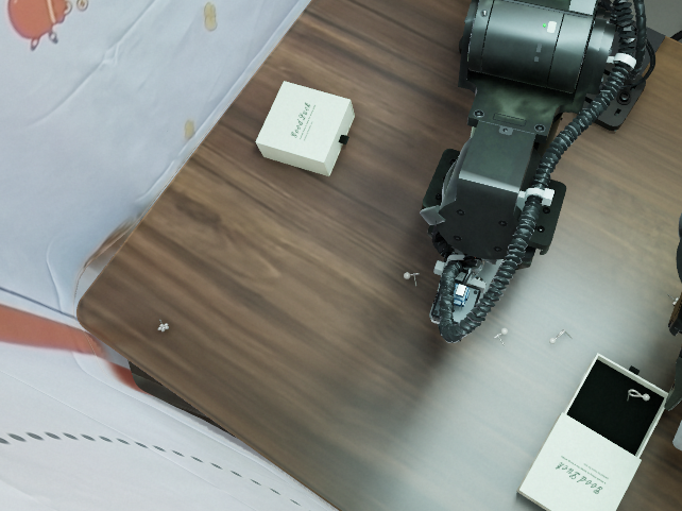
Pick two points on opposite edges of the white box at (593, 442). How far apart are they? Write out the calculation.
Actual size ≈ 8.0 cm
Endpoints: (554, 420), (638, 467)
Size in the image = √((638 - 554)² + (467 - 420)²) = 96 px
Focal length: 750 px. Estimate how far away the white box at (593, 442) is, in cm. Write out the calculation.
Depth = focal length · actual size / size in the image = 750 · 8.0 / 96 = 62.5 cm
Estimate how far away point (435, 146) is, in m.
0.802
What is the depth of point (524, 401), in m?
0.704
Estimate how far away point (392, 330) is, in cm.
73.6
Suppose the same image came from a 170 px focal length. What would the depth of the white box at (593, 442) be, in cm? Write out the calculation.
Depth = focal length · actual size / size in the image = 170 · 8.0 / 96 = 14.2 cm
